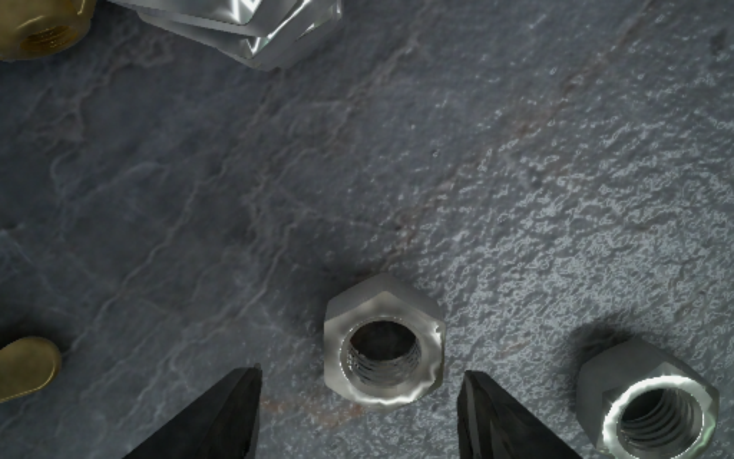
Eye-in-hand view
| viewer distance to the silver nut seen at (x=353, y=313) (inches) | 3.8 |
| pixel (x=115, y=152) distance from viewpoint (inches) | 4.0 |
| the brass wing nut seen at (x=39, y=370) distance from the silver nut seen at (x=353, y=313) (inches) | 2.7 |
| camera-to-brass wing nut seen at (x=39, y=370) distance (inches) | 4.2 |
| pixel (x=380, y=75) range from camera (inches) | 3.8 |
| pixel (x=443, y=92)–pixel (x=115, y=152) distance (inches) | 2.6 |
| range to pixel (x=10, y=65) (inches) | 3.8 |
